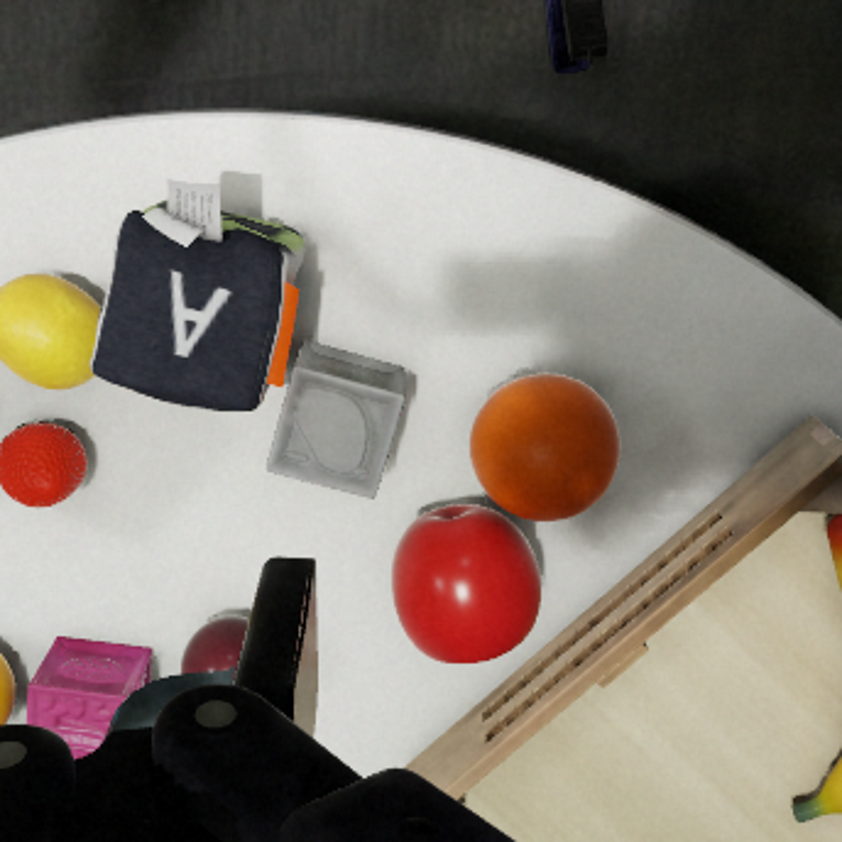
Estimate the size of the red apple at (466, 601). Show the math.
Physical span ≈ 7.8 cm
Edges: (466, 504), (466, 663)
Apparent span = 663 − 504 = 159 px
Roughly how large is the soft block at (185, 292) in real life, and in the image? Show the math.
Physical span ≈ 8.1 cm
Edges: (110, 279), (295, 313)
Apparent span = √((295 − 110)² + (313 − 279)²) = 188 px
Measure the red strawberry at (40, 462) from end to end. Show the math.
Physical span ≈ 4.3 cm
Edges: (0, 483), (80, 443)
Apparent span = √((80 − 0)² + (483 − 443)²) = 89 px
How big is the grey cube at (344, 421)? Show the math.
Physical span ≈ 5.4 cm
Edges: (281, 404), (393, 435)
Apparent span = √((393 − 281)² + (435 − 404)²) = 116 px
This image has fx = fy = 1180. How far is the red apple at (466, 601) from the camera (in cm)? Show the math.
Distance from the camera = focal length × physical span / apparent span = 1180 × 7.8 / 159 = 57.9 cm
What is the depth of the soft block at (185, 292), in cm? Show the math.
Distance from the camera = focal length × physical span / apparent span = 1180 × 8.1 / 188 = 50.8 cm
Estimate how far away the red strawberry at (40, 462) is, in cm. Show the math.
Distance from the camera = focal length × physical span / apparent span = 1180 × 4.3 / 89 = 57.0 cm
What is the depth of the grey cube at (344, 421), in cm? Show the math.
Distance from the camera = focal length × physical span / apparent span = 1180 × 5.4 / 116 = 54.9 cm
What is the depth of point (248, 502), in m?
0.625
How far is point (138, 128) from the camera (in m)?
0.571
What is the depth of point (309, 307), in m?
0.594
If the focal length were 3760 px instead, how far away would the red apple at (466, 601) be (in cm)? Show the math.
Distance from the camera = focal length × physical span / apparent span = 3760 × 7.8 / 159 = 184.5 cm
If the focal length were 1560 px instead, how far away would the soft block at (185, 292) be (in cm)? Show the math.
Distance from the camera = focal length × physical span / apparent span = 1560 × 8.1 / 188 = 67.2 cm
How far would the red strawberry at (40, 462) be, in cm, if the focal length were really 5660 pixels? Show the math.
Distance from the camera = focal length × physical span / apparent span = 5660 × 4.3 / 89 = 273.5 cm
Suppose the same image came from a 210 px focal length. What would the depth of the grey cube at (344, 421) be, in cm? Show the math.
Distance from the camera = focal length × physical span / apparent span = 210 × 5.4 / 116 = 9.8 cm
